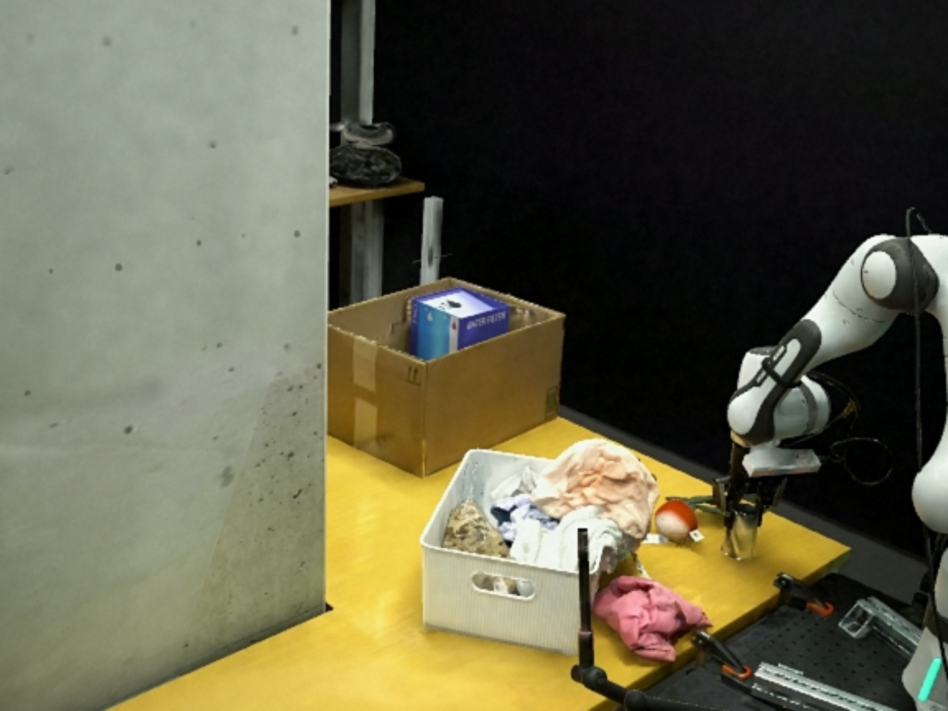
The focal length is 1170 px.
From the viewpoint of this photo, the red toy vegetable at <672, 522> is 2.2m away.
Between the brown cardboard box at <511, 400> and the light pink cloth at <603, 479>, the one closer to the camera is the light pink cloth.
